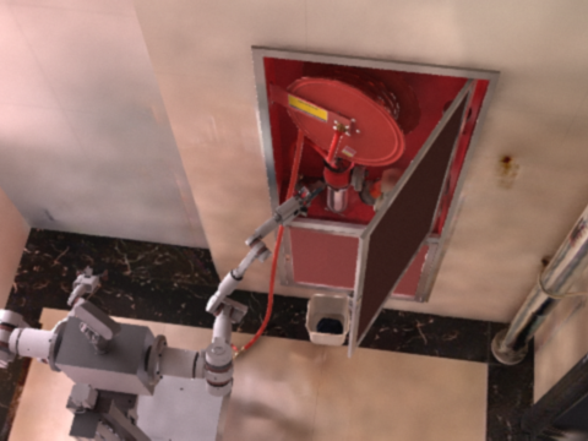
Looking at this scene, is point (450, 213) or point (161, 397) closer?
point (450, 213)

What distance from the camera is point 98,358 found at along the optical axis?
2.538 metres

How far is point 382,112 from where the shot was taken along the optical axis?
7.680ft

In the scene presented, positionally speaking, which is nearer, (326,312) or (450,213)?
(450,213)

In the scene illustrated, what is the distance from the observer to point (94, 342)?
8.014 feet

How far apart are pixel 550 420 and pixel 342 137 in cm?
164.7

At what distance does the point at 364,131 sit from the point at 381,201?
611 millimetres

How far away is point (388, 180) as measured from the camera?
300.5 centimetres

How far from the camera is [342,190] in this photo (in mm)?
3021

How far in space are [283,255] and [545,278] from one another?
1.135m

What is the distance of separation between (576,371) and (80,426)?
1.752 meters

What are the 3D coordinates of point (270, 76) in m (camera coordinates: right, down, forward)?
(-0.078, -0.472, 2.575)

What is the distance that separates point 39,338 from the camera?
103.33 inches

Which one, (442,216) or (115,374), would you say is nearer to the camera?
(115,374)

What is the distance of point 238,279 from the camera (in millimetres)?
2838

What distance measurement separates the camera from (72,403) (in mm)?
2503

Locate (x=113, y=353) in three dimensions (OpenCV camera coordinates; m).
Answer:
(-0.581, 0.428, 2.544)
